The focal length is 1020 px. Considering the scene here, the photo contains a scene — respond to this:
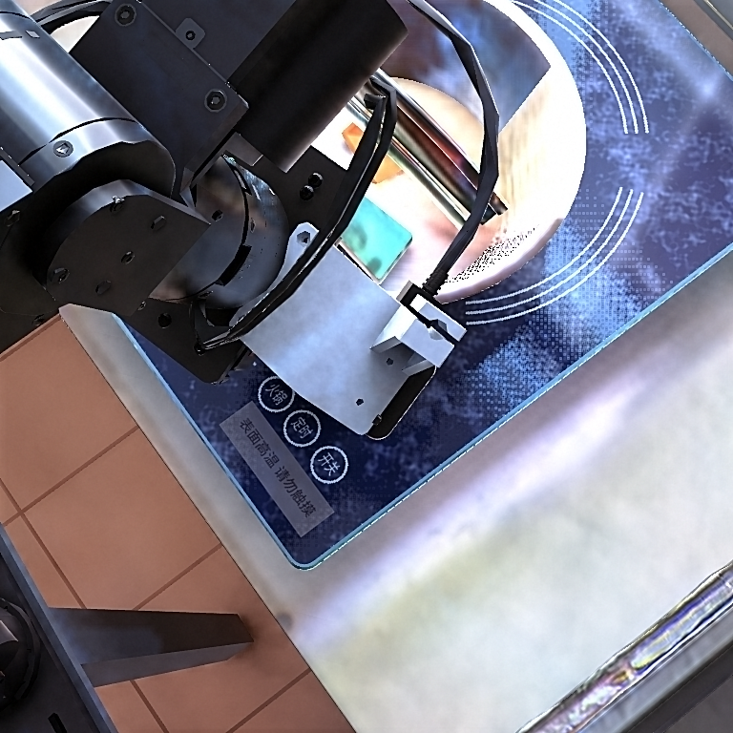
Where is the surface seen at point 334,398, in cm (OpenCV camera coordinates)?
(-1.3, 1.3, 40.0)

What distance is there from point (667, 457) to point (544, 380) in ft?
0.331

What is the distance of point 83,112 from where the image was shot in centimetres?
23.5

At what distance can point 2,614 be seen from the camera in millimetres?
548

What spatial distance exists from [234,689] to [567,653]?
84.4cm

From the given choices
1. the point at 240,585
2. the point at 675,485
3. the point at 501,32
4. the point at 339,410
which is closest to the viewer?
the point at 339,410

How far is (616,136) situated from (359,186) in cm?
31.2

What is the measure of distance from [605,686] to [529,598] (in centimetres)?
6.2

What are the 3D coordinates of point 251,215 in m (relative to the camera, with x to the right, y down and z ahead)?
(-0.040, -0.053, 0.355)

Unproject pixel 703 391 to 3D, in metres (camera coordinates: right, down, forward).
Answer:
(0.201, 0.015, 0.608)

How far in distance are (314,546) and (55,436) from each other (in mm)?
967

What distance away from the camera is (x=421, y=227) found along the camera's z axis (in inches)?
22.00

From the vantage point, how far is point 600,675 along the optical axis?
0.566 meters

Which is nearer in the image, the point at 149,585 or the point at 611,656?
the point at 611,656

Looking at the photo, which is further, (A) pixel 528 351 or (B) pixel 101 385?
(B) pixel 101 385

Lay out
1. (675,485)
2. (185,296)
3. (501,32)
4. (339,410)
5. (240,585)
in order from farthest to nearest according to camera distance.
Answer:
(240,585) > (675,485) > (501,32) > (339,410) > (185,296)

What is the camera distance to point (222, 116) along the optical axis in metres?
0.278

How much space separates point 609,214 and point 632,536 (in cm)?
18.6

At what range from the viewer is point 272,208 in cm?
38.4

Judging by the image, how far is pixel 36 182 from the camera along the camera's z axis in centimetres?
22.4

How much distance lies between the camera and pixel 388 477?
21.60 inches

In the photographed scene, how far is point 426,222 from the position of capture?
56.0 cm
